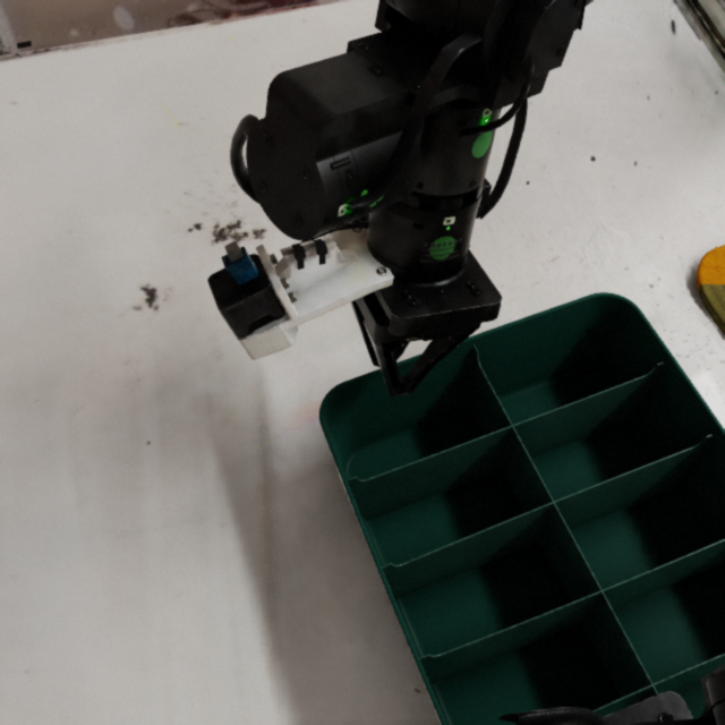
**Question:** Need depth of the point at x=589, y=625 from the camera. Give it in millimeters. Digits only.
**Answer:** 564

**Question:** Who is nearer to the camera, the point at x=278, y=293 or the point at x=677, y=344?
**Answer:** point at x=278, y=293

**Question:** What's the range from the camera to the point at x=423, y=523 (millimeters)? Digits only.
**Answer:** 618

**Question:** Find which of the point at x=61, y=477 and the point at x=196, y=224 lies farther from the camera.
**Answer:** point at x=196, y=224

